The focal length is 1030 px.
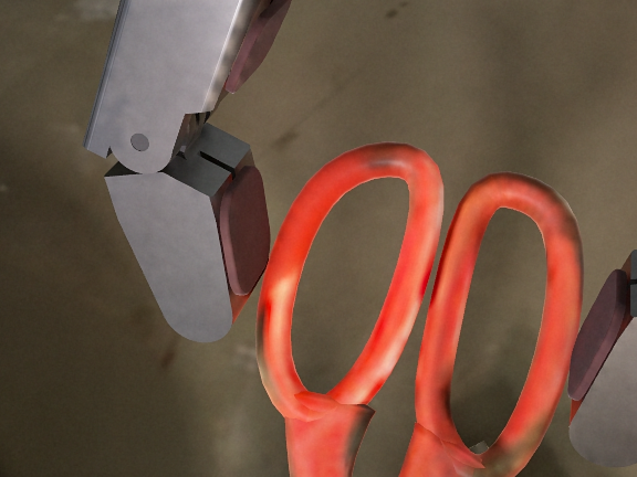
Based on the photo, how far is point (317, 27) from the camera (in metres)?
0.53

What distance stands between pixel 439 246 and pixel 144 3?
0.867 feet

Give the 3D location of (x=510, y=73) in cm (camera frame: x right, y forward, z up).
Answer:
(9.4, 50.8, 8.1)

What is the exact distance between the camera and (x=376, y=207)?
487 millimetres

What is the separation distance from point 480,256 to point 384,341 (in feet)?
0.63

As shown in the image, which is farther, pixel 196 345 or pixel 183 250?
pixel 196 345

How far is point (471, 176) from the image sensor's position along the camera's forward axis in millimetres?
489

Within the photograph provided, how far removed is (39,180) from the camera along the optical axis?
0.50 m

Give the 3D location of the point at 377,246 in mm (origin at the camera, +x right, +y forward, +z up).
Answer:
(27, 479, -4)

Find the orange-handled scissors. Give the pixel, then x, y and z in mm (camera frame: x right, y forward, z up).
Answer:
(333, 423), at (4, 291, -52)

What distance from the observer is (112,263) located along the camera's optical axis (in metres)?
0.48

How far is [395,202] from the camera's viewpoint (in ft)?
1.60

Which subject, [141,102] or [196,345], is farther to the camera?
[196,345]

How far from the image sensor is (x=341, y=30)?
1.720ft

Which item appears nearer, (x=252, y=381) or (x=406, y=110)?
(x=252, y=381)

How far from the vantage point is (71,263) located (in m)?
0.49

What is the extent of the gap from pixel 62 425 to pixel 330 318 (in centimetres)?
12.9

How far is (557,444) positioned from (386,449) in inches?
2.85
